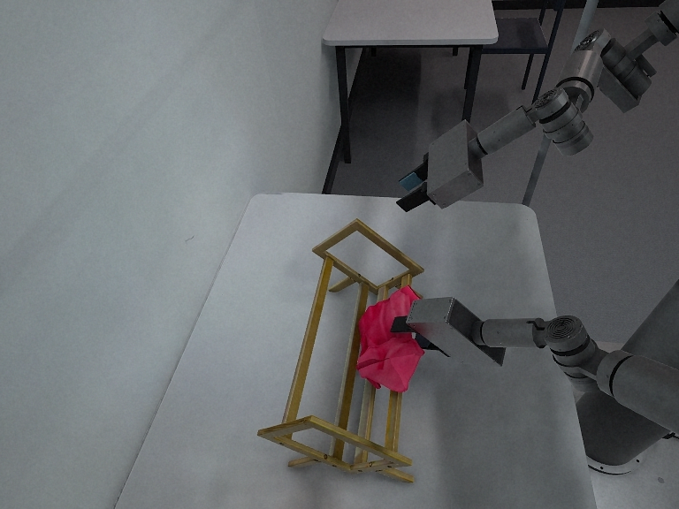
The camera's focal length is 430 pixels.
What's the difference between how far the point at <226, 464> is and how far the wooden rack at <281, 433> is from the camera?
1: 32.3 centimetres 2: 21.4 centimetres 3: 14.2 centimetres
3
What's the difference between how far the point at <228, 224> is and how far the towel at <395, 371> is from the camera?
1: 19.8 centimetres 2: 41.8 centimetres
2
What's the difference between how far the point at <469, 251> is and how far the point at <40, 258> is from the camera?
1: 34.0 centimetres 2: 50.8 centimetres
2
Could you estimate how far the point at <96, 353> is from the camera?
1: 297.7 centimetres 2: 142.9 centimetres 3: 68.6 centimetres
3
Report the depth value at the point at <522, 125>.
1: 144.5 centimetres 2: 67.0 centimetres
2
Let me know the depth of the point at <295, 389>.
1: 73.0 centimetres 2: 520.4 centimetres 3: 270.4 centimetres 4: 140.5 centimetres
1
